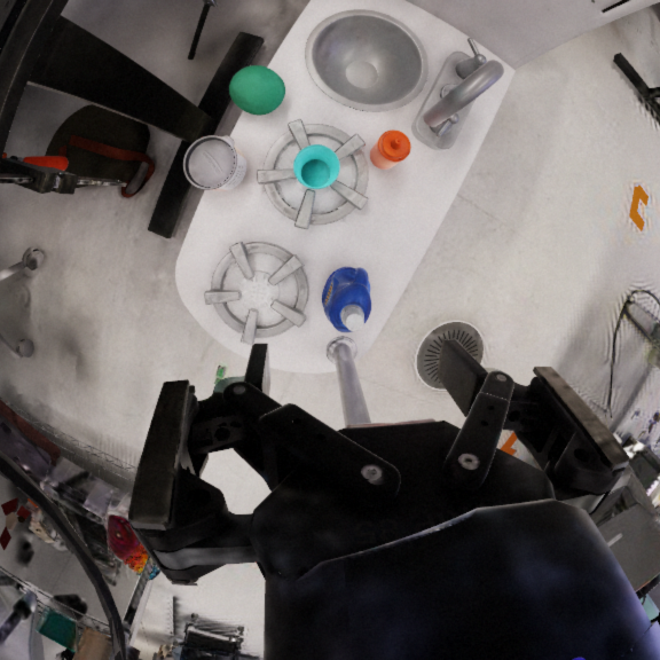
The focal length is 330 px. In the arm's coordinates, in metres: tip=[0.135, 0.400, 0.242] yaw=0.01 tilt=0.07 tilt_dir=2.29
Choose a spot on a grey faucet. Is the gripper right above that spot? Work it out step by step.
Grey faucet: at (455, 99)
Spot straight below the gripper: (327, 262)
Offset right in the image ≈ 0.108 m
Offset up in the image ≈ 0.179 m
Image right, in the arm's axes = (cos(yaw), sin(yaw)) = (cos(0.01), sin(0.01)) = (1.000, 0.010)
Image up, in the arm's axes = (-sin(yaw), cos(yaw)) = (-0.010, 1.000)
Move = offset right × image right + offset up × image up = 0.108 × (1.000, 0.010) + 0.179 × (-0.010, 1.000) = (0.106, 0.180) m
Goal = tip + move = (0.135, 0.400) + (0.106, 0.180) = (0.241, 0.580) m
Length of the move = √(0.106² + 0.180²) = 0.209 m
Lined up (within 0.02 m)? 0.209 ≥ 0.02, so no
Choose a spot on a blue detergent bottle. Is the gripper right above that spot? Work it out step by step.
Blue detergent bottle: at (334, 293)
Spot straight below the gripper: (327, 262)
Offset right in the image ≈ 0.004 m
Offset up in the image ≈ -0.023 m
Image right, in the arm's axes = (cos(yaw), sin(yaw)) = (cos(0.01), sin(0.01)) = (1.000, 0.010)
Image up, in the arm's axes = (-sin(yaw), cos(yaw)) = (-0.010, 1.000)
Move = offset right × image right + offset up × image up = 0.004 × (1.000, 0.010) + (-0.023) × (-0.010, 1.000) = (0.004, -0.023) m
Goal = tip + move = (0.135, 0.400) + (0.004, -0.023) = (0.139, 0.377) m
Length of the move = √(0.004² + (-0.023)²) = 0.023 m
Lined up (within 0.02 m)? 0.023 ≥ 0.02, so no
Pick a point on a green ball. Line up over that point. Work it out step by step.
Green ball: at (258, 92)
Spot straight below the gripper: (327, 262)
Offset right in the image ≈ -0.078 m
Offset up in the image ≈ 0.210 m
Image right, in the arm's axes = (cos(yaw), sin(yaw)) = (cos(0.01), sin(0.01)) = (1.000, 0.010)
Image up, in the arm's axes = (-sin(yaw), cos(yaw)) = (-0.010, 1.000)
Move = offset right × image right + offset up × image up = -0.078 × (1.000, 0.010) + 0.210 × (-0.010, 1.000) = (-0.080, 0.209) m
Goal = tip + move = (0.135, 0.400) + (-0.080, 0.209) = (0.055, 0.609) m
Length of the move = √((-0.080)² + 0.209²) = 0.224 m
Lined up before moving (within 0.02 m)? 0.224 ≥ 0.02, so no
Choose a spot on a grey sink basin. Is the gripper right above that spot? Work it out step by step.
Grey sink basin: at (391, 71)
Spot straight below the gripper: (327, 262)
Offset right in the image ≈ 0.099 m
Offset up in the image ≈ 0.289 m
Image right, in the arm's axes = (cos(yaw), sin(yaw)) = (cos(0.01), sin(0.01)) = (1.000, 0.010)
Image up, in the arm's axes = (-sin(yaw), cos(yaw)) = (-0.010, 1.000)
Move = offset right × image right + offset up × image up = 0.099 × (1.000, 0.010) + 0.289 × (-0.010, 1.000) = (0.096, 0.290) m
Goal = tip + move = (0.135, 0.400) + (0.096, 0.290) = (0.231, 0.690) m
Length of the move = √(0.096² + 0.290²) = 0.305 m
Lined up (within 0.02 m)? 0.305 ≥ 0.02, so no
